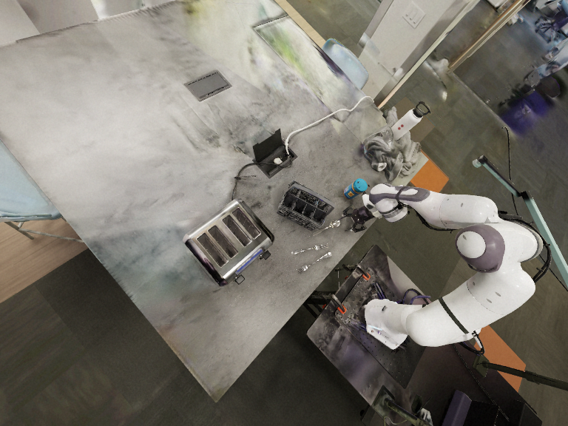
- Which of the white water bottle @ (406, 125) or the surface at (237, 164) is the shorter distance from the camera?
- the surface at (237, 164)
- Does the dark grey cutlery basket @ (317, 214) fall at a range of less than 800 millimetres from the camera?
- no
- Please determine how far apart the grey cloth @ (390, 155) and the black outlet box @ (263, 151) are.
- about 769 millimetres
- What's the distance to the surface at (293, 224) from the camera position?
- about 1144 millimetres
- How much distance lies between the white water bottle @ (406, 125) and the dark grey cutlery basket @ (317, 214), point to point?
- about 843 millimetres
